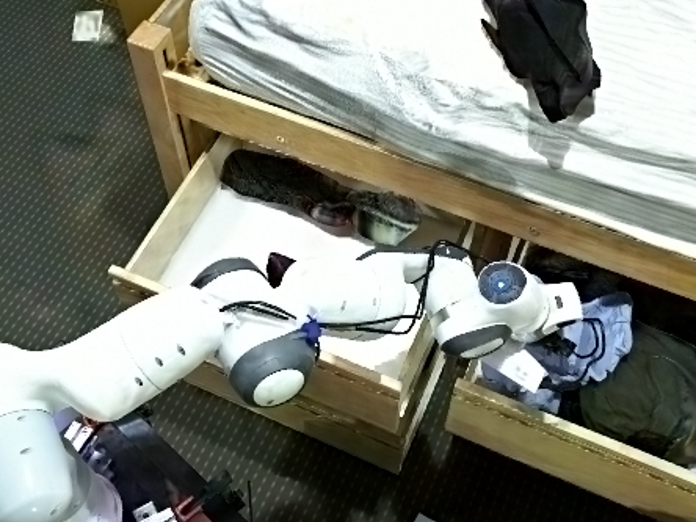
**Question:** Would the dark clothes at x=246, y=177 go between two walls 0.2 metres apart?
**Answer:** Yes

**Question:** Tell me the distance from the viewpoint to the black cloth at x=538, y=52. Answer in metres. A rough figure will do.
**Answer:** 1.3

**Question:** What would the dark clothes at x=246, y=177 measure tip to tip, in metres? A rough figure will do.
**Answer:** 0.3

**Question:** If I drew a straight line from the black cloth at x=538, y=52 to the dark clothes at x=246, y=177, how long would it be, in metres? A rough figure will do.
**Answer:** 0.8

